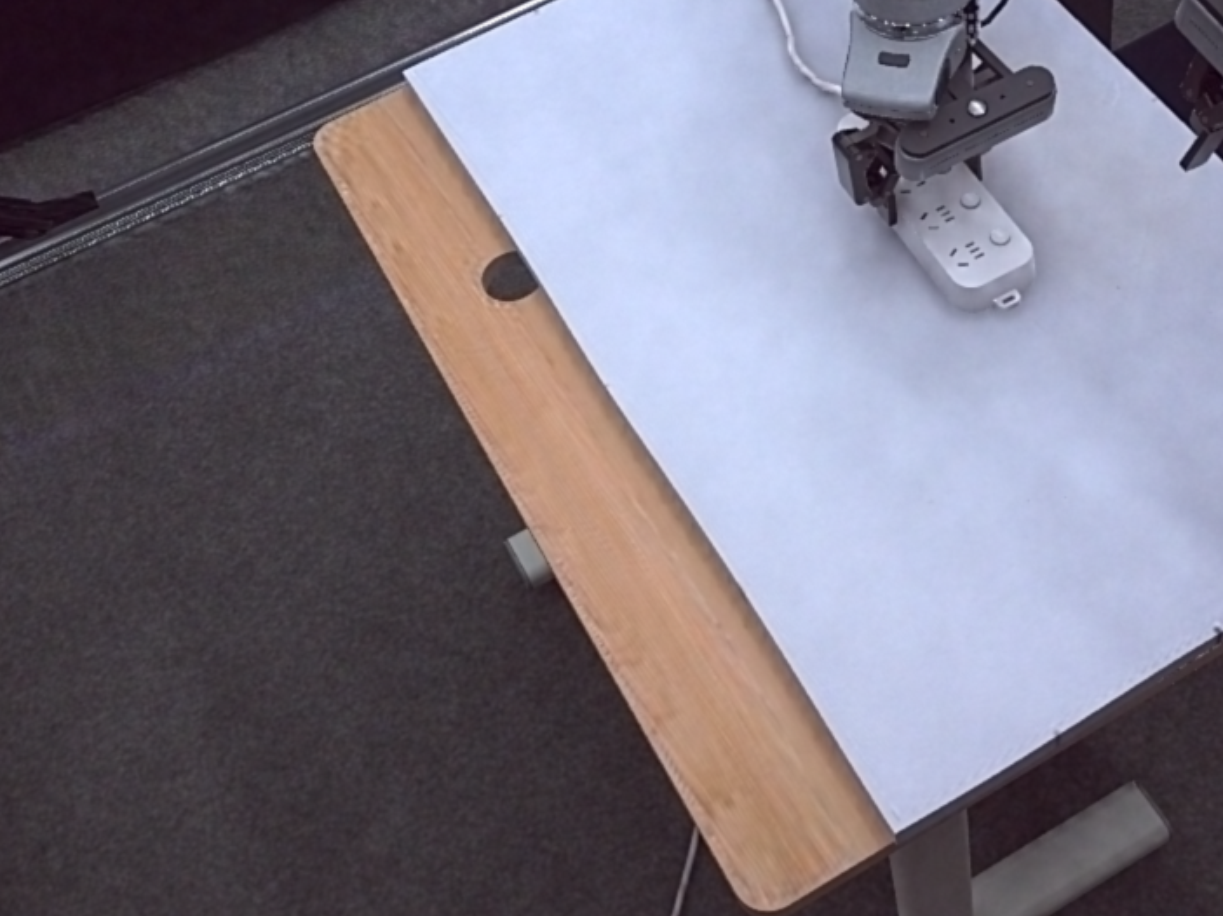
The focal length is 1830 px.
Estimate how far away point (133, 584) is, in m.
2.102
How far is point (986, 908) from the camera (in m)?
1.708
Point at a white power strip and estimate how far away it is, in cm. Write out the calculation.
Location: (966, 239)
Endpoints: (924, 267), (1001, 208)
Size in the image = sqrt((1001 - 924)**2 + (267 - 208)**2) = 97 px
Real size ~ 7.3 cm
Depth = focal length * real size / size in the image = 1830 * 7.3 / 97 = 137.7 cm
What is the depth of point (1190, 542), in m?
1.225
